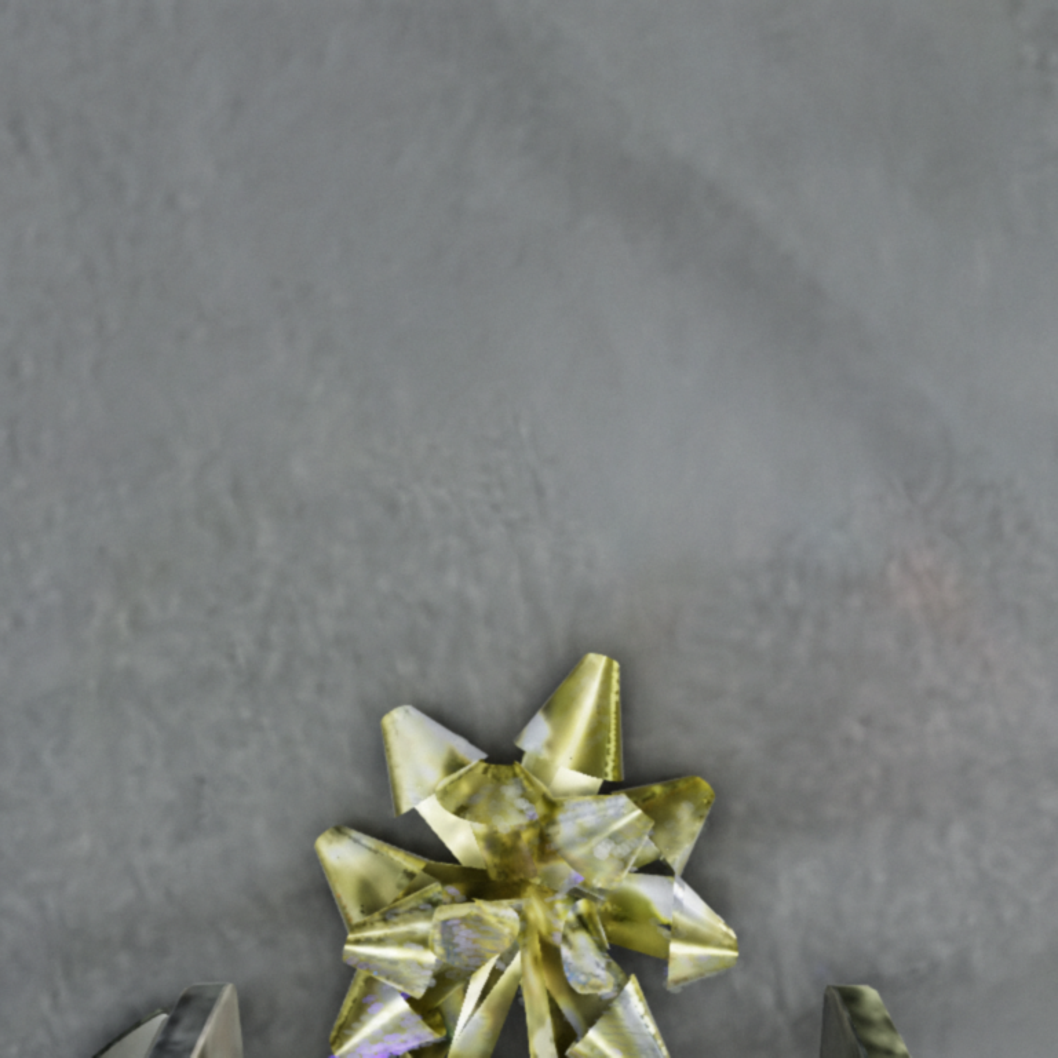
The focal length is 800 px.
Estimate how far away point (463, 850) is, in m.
0.141
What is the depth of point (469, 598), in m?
0.141
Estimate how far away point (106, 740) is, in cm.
14.3
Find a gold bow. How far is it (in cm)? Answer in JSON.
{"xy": [568, 898], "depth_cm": 13.0}
